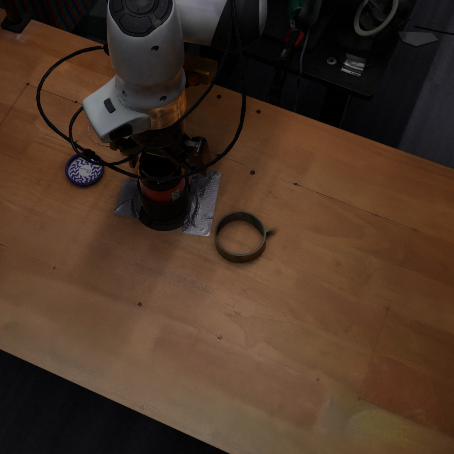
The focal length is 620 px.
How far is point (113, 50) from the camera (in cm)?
68.5
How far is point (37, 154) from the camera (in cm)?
109.3
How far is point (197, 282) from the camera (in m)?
0.994
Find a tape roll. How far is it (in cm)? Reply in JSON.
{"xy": [239, 216], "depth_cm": 103.1}
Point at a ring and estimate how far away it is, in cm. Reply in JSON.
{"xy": [387, 13], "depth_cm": 113.7}
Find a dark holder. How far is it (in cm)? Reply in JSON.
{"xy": [154, 218], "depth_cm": 102.9}
